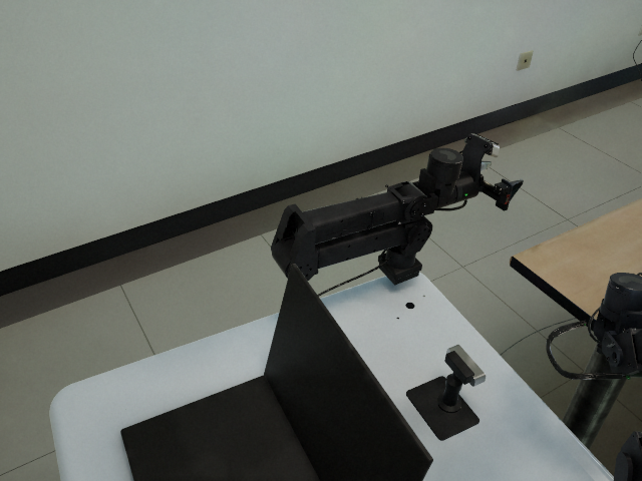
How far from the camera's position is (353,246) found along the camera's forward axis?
3.661 ft

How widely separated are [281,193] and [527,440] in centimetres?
185.1

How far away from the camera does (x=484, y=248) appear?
2468 mm

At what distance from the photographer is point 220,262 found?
2.398 m

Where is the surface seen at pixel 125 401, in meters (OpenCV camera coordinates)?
(-0.342, 0.282, 1.046)

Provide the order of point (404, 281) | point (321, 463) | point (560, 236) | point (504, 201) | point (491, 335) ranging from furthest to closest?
point (491, 335)
point (560, 236)
point (404, 281)
point (504, 201)
point (321, 463)

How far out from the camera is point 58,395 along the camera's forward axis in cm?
105.8

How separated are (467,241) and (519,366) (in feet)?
2.157

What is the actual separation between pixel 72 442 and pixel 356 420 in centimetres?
49.8

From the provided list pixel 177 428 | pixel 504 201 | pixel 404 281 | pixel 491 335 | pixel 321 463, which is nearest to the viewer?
pixel 321 463

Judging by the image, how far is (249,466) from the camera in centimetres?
93.2

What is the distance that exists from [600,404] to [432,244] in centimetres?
124.3

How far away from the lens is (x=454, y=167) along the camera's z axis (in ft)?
3.648

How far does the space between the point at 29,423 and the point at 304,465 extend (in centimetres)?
126.1

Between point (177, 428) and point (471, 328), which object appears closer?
point (177, 428)

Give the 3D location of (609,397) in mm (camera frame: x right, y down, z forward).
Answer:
(620, 337, 1283)

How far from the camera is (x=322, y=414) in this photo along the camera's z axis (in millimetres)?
890

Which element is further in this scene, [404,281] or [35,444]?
[35,444]

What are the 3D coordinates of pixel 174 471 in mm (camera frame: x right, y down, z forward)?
(-227, 357, 924)

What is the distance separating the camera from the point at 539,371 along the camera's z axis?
198.3 centimetres

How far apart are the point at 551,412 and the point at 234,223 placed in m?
1.769

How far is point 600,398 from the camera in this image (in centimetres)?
129.0

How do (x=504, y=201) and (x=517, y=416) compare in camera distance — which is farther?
(x=504, y=201)
